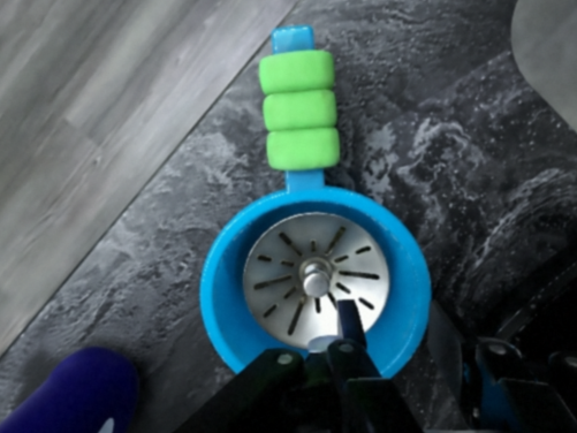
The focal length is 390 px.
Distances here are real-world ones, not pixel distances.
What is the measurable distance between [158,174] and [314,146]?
0.109 metres

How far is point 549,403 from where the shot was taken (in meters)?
0.085

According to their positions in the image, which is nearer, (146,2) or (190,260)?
(190,260)

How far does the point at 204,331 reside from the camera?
25.9 cm

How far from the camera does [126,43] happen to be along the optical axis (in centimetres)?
105.2

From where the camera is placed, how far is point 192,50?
1047mm

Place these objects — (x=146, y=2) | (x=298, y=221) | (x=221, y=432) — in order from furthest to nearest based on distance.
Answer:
(x=146, y=2), (x=298, y=221), (x=221, y=432)

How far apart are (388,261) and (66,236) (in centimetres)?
119.2

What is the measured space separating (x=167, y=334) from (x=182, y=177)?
0.342 feet

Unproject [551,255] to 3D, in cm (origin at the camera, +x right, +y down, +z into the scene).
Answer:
(16.1, 2.3, 23.6)

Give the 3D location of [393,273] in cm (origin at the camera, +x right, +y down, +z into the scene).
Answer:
(6.4, 3.4, 23.7)

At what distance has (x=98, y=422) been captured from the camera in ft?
0.697

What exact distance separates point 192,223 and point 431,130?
0.154 m

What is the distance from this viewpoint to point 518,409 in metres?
0.083

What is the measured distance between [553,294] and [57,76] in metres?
1.255

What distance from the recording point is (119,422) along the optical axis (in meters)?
0.240

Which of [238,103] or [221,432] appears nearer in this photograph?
[221,432]

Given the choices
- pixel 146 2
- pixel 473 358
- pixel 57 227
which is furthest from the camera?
pixel 57 227

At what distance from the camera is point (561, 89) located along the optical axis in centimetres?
34.7

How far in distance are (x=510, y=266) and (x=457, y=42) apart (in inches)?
5.45

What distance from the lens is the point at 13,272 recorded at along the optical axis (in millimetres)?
1219

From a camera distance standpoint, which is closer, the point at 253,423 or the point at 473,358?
the point at 253,423

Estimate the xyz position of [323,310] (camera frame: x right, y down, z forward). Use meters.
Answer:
(0.021, 0.056, 0.237)
